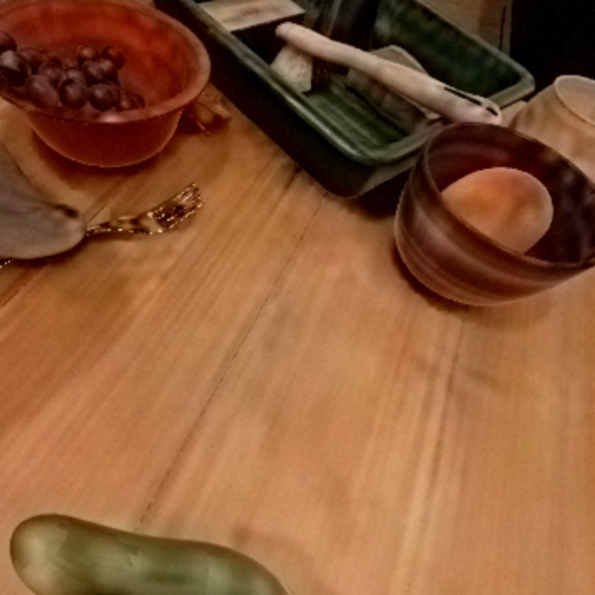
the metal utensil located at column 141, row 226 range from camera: 0.305 m.
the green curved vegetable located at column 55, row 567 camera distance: 0.053 m.
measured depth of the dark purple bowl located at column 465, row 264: 0.290 m.
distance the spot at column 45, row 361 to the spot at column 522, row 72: 0.517 m.
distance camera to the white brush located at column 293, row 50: 0.447 m.
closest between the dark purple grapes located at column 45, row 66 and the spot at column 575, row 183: The dark purple grapes located at column 45, row 66.
